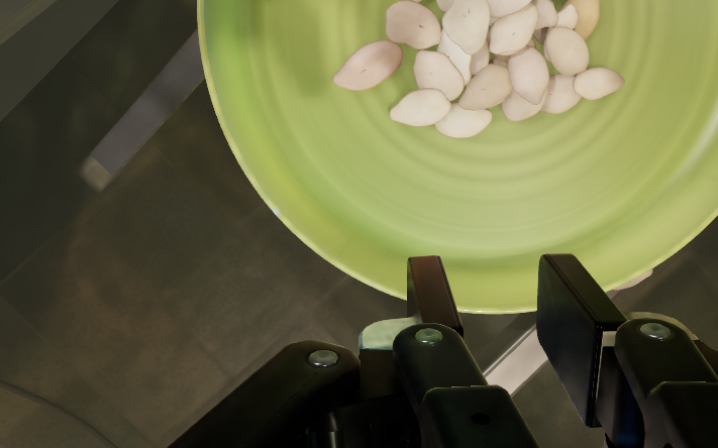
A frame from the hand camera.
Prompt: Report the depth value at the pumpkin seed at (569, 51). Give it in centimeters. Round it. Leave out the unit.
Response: 23

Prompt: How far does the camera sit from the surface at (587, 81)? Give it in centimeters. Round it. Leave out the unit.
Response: 24

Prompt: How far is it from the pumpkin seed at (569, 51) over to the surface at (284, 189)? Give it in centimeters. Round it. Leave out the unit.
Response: 10

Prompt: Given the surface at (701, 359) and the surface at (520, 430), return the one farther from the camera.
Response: surface at (701, 359)

